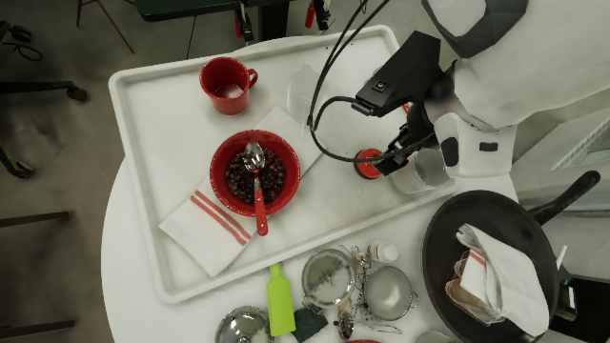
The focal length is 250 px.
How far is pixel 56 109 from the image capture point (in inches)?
45.46

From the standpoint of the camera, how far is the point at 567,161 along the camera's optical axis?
46.74 inches

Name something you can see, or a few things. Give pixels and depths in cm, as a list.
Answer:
- red handled utensil (258, 193): 44.7 cm
- red mug (233, 88): 54.4 cm
- white folded towel (488, 273): 45.3 cm
- office chair (34, 86): 104.6 cm
- red bowl (225, 195): 45.1 cm

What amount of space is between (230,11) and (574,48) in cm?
163.4

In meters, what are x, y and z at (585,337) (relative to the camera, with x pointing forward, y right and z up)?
(0.598, 0.676, -0.400)

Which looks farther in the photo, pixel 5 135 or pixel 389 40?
pixel 5 135

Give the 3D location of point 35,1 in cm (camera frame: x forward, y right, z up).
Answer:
(124.9, -135.4, 85.6)

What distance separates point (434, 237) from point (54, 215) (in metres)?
1.36

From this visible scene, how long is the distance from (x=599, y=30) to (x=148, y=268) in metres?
0.60

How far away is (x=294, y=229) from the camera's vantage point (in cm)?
50.1

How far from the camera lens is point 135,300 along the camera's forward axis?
0.43 m

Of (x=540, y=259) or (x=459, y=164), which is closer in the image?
(x=459, y=164)

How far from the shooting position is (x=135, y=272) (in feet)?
1.45

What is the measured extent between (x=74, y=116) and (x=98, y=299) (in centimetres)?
82.8

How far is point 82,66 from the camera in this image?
1.22 meters

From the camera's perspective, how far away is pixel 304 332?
0.45 meters

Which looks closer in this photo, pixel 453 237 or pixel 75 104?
pixel 453 237

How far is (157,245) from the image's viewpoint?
1.435 ft
